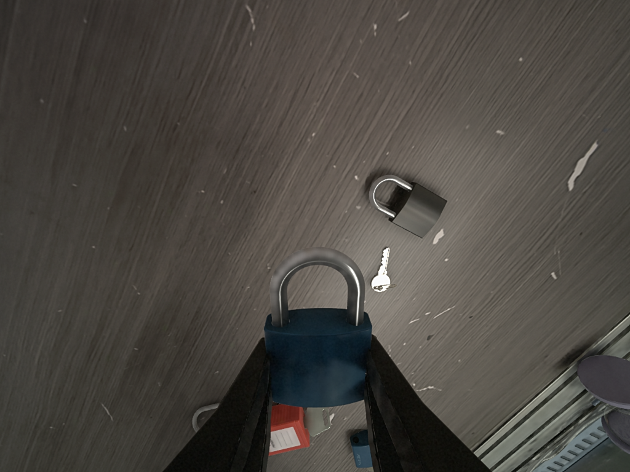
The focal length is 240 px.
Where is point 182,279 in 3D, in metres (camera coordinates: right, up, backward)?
(-0.104, -0.034, -0.188)

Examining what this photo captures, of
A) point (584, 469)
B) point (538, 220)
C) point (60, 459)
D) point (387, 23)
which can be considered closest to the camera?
point (387, 23)

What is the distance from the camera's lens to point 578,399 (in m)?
0.262

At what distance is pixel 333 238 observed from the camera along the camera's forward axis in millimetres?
184

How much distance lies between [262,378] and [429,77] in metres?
0.188

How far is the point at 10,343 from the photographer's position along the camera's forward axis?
19.6 cm

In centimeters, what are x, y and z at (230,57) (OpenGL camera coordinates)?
(-5.1, 10.7, -14.4)

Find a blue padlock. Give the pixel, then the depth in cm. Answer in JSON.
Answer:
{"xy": [330, 352], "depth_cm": 8.1}

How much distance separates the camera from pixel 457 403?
25.2cm

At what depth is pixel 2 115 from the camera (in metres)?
0.146

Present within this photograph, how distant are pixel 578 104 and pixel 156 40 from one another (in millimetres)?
273

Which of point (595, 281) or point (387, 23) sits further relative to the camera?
point (595, 281)

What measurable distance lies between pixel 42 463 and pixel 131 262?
0.844ft

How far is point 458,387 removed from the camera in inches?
9.63

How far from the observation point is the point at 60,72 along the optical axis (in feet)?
0.461

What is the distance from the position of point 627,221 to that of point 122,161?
1.261 ft

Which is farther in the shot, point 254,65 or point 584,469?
point 584,469

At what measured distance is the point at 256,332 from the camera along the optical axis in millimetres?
208

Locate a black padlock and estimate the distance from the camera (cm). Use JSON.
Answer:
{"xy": [406, 214], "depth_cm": 16.8}
